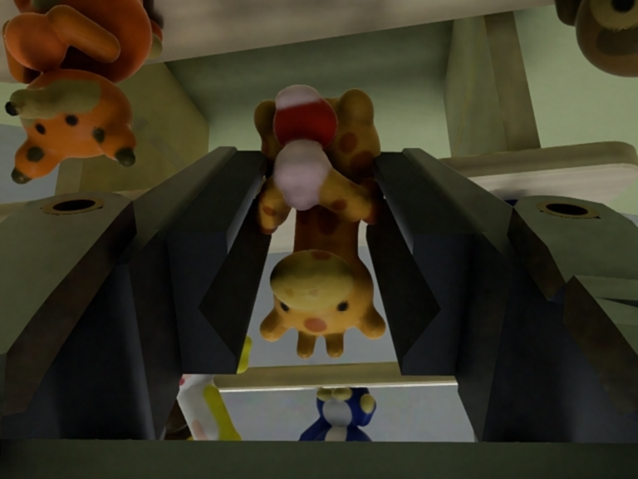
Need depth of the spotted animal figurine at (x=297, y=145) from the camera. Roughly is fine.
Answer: about 3 inches
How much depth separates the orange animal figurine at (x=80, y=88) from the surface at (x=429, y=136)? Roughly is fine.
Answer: about 7 inches
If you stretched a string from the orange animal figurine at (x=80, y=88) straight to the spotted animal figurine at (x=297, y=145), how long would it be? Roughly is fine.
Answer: about 2 inches
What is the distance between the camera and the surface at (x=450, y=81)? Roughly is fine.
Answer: about 9 inches
